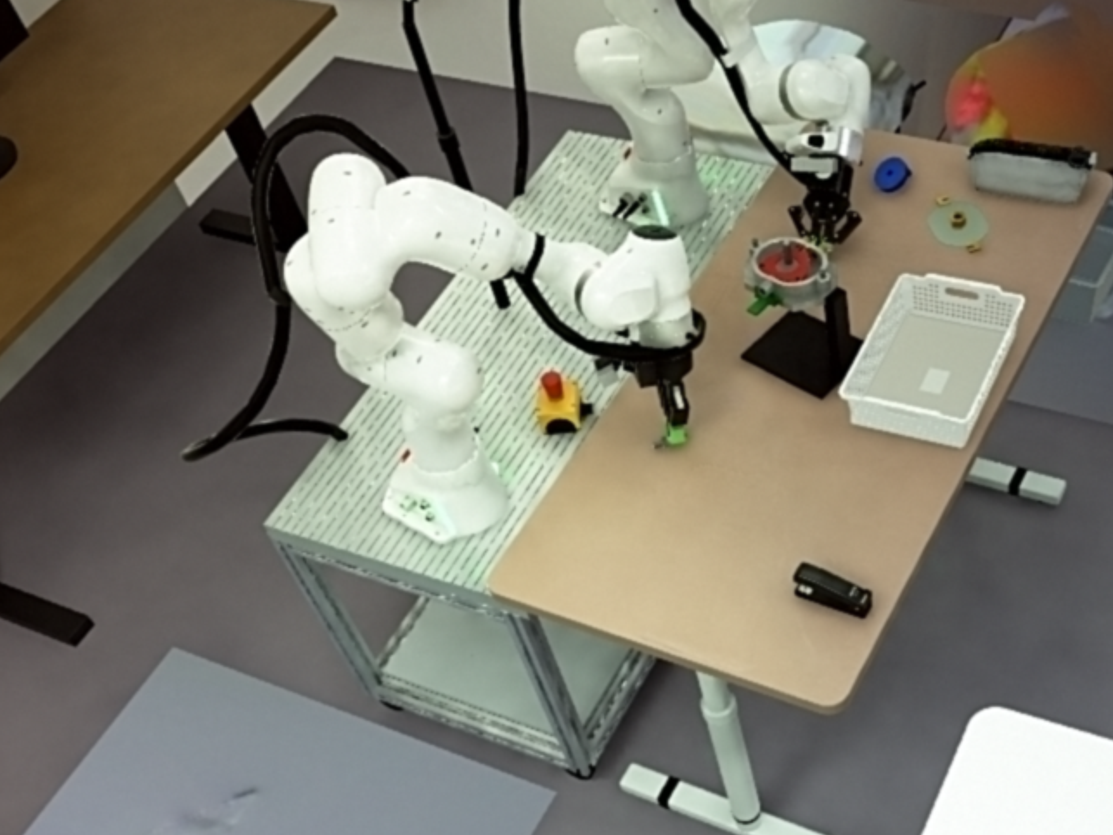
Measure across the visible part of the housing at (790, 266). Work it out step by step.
Real span ≈ 11.7 cm
Edges: (753, 271), (827, 263)
Span in pixels = √((827 - 753)² + (271 - 263)²) = 74 px
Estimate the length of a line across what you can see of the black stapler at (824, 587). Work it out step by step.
Real span ≈ 12.2 cm
Edges: (793, 576), (872, 604)
Span in pixels = √((872 - 793)² + (604 - 576)²) = 84 px
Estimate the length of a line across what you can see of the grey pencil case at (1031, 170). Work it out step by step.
Real span ≈ 21.1 cm
Edges: (969, 165), (1088, 176)
Span in pixels = √((1088 - 969)² + (176 - 165)²) = 120 px
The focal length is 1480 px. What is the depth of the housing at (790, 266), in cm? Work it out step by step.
Distance from the camera = focal length · real span / span in pixels = 1480 · 11.7 / 74 = 234.0 cm
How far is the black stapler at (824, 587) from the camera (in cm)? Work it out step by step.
Distance from the camera = focal length · real span / span in pixels = 1480 · 12.2 / 84 = 215.0 cm
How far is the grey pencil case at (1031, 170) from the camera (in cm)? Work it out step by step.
Distance from the camera = focal length · real span / span in pixels = 1480 · 21.1 / 120 = 260.2 cm
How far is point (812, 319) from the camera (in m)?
2.523
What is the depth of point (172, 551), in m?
3.514
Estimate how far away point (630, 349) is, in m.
2.223
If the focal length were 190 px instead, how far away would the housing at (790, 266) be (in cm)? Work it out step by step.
Distance from the camera = focal length · real span / span in pixels = 190 · 11.7 / 74 = 30.0 cm
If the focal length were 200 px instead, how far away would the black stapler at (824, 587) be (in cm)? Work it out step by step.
Distance from the camera = focal length · real span / span in pixels = 200 · 12.2 / 84 = 29.0 cm
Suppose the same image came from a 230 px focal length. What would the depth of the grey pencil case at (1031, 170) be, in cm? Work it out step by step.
Distance from the camera = focal length · real span / span in pixels = 230 · 21.1 / 120 = 40.4 cm
